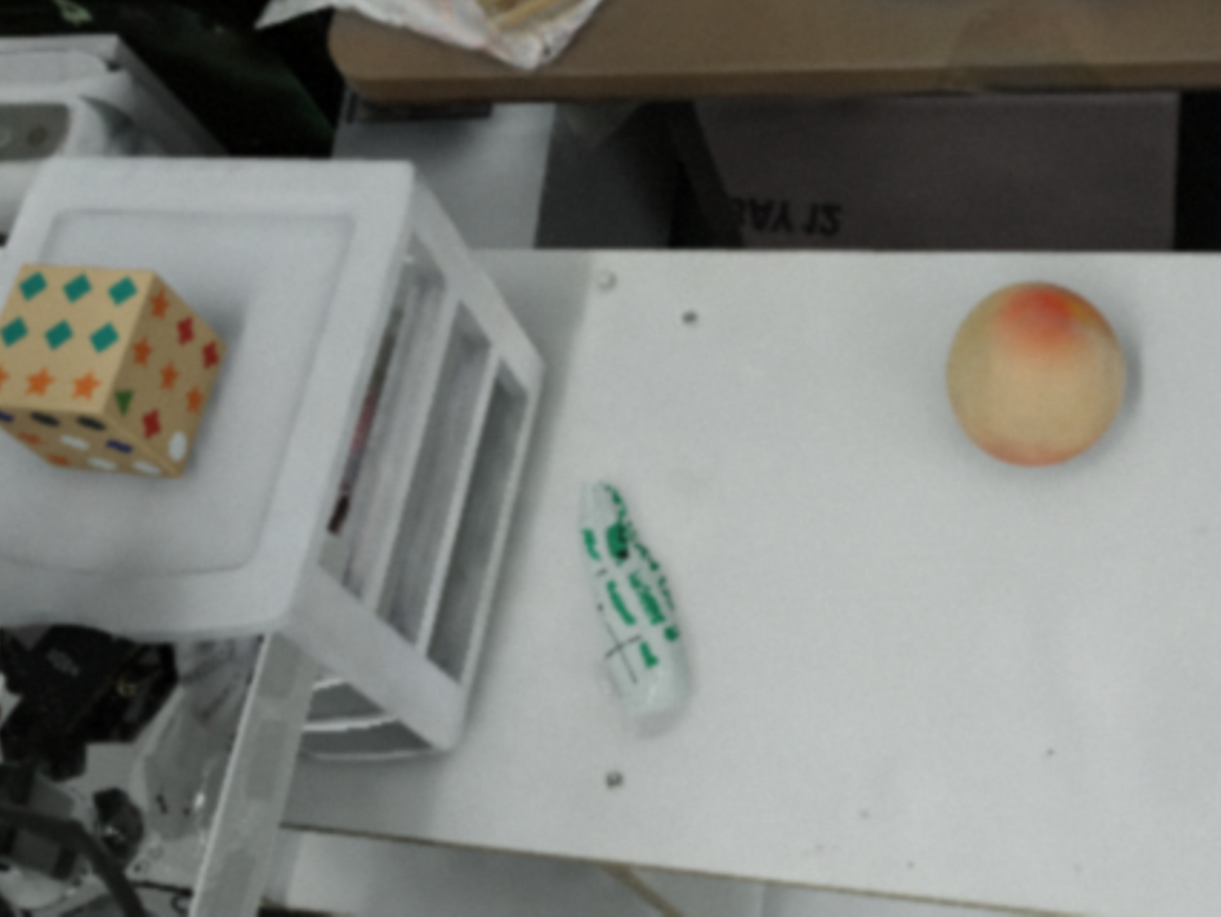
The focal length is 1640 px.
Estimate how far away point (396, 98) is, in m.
1.041
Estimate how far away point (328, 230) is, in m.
0.657
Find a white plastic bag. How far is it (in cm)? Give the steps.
Pixel: (660, 680)
Endpoints: (601, 477), (653, 733)
Apparent size = sqrt((653 - 601)^2 + (733 - 477)^2) = 261 px
Real size: about 11.8 cm
Depth = focal length * real size / apparent size = 1640 * 11.8 / 261 = 74.1 cm
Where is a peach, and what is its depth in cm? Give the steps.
Pixel: (1067, 362)
Endpoints: (969, 440), (1100, 309)
Apparent size = sqrt((1100 - 969)^2 + (440 - 309)^2) = 185 px
Real size: about 7.8 cm
Depth = focal length * real size / apparent size = 1640 * 7.8 / 185 = 69.1 cm
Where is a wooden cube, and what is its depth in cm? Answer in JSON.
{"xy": [147, 359], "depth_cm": 58.9}
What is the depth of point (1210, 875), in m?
0.626
